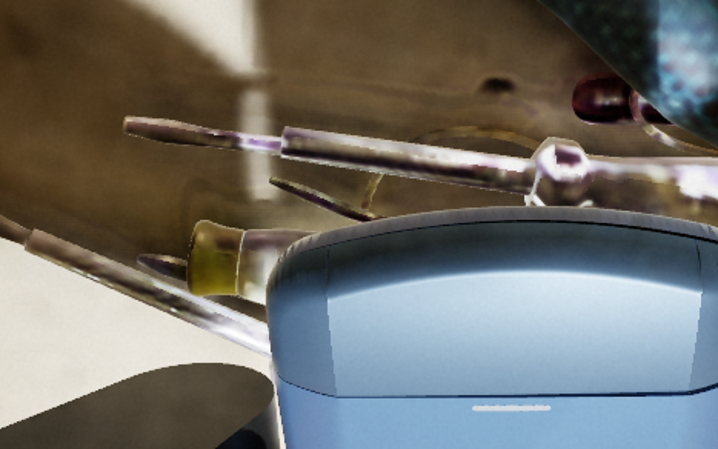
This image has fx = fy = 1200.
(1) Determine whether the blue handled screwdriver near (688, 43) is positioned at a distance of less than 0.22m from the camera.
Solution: yes
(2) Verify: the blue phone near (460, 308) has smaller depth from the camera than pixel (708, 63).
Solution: yes
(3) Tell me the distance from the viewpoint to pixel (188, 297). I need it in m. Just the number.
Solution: 0.221
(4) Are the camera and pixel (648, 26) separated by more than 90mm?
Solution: yes
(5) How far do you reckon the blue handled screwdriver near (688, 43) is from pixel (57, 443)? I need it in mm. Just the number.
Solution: 105
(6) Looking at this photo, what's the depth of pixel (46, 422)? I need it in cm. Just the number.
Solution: 16.2
